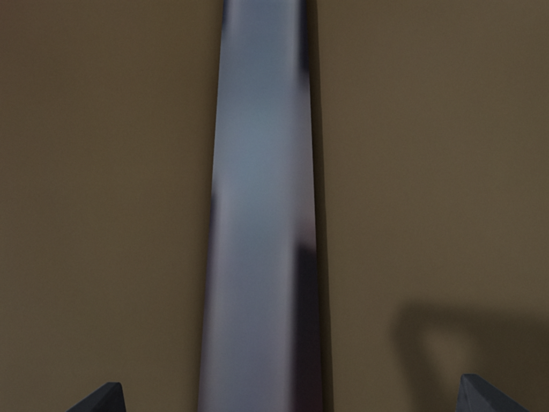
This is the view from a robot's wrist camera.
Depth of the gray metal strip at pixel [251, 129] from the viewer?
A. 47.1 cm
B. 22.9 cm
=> B. 22.9 cm
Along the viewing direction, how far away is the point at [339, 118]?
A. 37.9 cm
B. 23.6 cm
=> B. 23.6 cm
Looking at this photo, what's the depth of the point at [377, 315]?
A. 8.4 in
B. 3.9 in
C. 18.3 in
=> A. 8.4 in
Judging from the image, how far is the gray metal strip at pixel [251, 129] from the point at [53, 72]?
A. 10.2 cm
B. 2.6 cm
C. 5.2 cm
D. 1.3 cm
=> A. 10.2 cm
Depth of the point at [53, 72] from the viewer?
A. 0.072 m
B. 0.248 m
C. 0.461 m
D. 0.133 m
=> B. 0.248 m
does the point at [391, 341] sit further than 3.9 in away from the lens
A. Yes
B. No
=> A. Yes
